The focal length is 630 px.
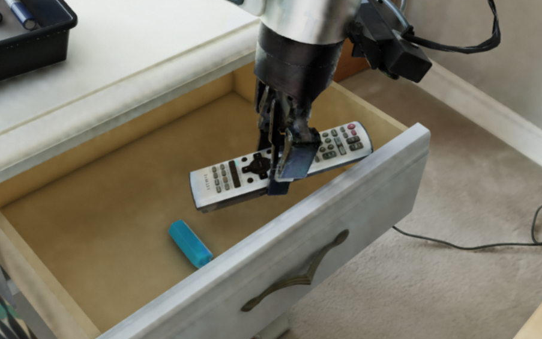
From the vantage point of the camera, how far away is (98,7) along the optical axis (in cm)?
70.0

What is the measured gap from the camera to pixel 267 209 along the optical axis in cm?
72.5

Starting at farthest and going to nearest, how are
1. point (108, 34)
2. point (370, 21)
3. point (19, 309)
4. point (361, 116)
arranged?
point (19, 309)
point (361, 116)
point (108, 34)
point (370, 21)

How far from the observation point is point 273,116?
1.922ft

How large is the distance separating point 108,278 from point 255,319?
163 mm

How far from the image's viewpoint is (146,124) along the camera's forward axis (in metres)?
0.802

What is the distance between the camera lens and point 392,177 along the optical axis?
2.116 feet

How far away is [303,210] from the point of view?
1.876 ft

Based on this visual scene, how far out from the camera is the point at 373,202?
2.106 ft

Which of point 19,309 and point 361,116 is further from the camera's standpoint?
point 19,309

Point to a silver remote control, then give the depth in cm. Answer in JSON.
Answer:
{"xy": [231, 178], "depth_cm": 64.7}

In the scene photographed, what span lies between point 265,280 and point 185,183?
0.735ft

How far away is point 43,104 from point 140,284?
0.203 meters

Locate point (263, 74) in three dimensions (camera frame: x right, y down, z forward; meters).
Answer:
(-0.007, -0.083, 0.558)

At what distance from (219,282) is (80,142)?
21.3cm

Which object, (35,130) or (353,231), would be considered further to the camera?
(353,231)

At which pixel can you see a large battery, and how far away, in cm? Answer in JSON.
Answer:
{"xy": [21, 11], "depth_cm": 63.4}

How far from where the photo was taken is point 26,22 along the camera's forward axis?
0.629 meters

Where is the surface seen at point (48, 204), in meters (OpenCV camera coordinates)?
(-0.252, 0.039, 0.718)
